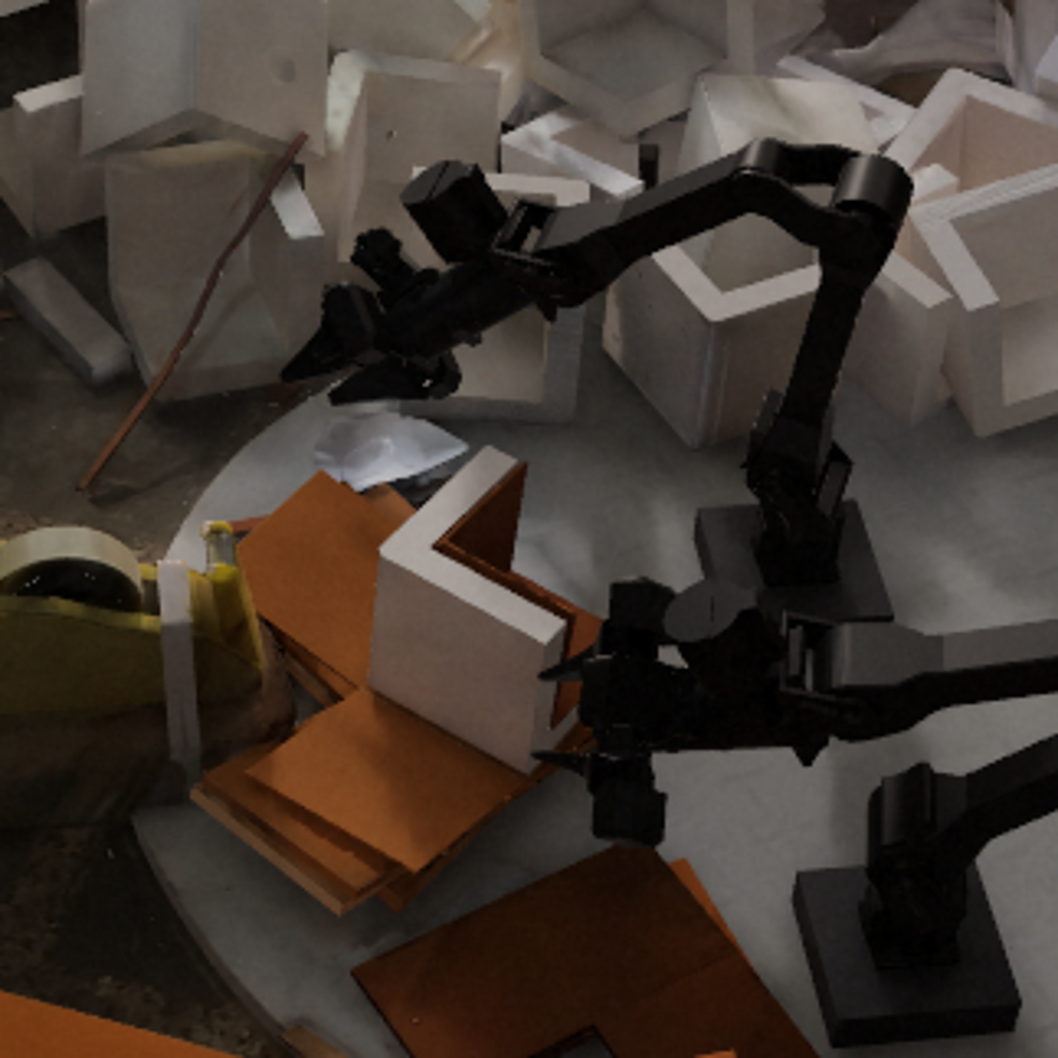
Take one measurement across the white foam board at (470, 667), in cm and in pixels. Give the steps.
Physical span ≈ 20.4 cm
Opposite edges: (422, 506), (498, 759)
Apparent span = √((498 − 422)² + (759 − 506)²) = 264 px
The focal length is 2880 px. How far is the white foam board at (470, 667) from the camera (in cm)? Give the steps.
Distance from the camera = focal length × physical span ÷ apparent span = 2880 × 20.4 ÷ 264 = 222.5 cm
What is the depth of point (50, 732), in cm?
214.3
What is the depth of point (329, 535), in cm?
233.7
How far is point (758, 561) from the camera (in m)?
2.387
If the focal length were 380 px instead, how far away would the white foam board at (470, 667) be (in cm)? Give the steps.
Distance from the camera = focal length × physical span ÷ apparent span = 380 × 20.4 ÷ 264 = 29.4 cm
